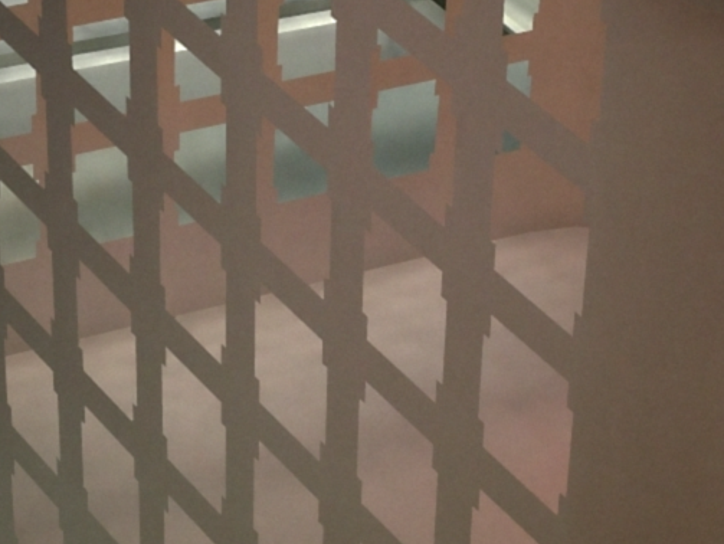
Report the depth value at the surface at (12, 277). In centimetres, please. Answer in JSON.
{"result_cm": 57.1}
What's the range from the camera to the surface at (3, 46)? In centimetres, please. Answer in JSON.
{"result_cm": 67.0}
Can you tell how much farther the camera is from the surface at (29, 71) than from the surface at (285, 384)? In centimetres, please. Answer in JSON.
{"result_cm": 9.5}
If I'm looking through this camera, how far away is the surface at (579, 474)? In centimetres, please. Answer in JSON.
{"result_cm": 35.5}
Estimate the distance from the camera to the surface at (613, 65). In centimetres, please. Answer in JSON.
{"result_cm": 32.9}
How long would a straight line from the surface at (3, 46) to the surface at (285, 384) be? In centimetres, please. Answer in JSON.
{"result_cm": 12.5}
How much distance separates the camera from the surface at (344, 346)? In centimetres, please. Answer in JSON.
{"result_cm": 39.3}
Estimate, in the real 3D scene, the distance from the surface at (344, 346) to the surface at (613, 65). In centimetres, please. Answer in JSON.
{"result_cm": 7.4}
